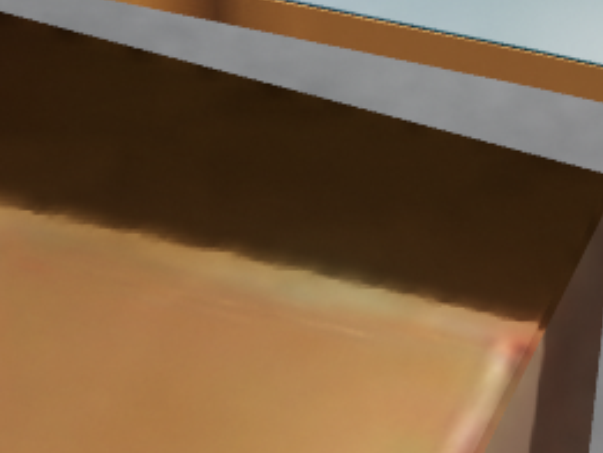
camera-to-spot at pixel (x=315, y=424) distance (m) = 1.42
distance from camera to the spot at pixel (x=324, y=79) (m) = 2.51
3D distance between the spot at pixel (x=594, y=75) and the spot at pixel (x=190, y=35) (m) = 1.23
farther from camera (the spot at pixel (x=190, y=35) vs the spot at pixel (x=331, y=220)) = spot at pixel (x=190, y=35)
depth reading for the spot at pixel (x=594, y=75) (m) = 1.37
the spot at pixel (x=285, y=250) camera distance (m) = 1.52
